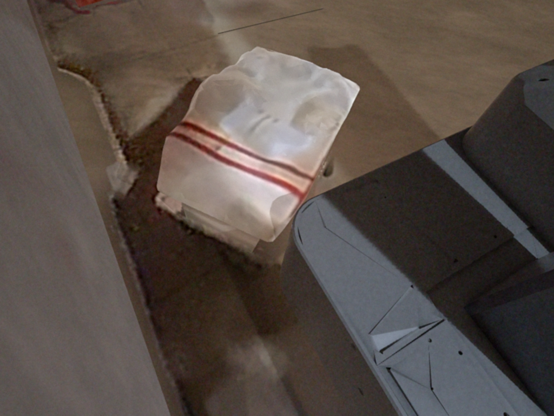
[request] Quick one: is the white towel at pixel (268, 161) under 20 inches wide?
[reply] yes
[request] how far away is the white towel at pixel (268, 161) from the camera in this shot
(in inches)
[reply] 19.0
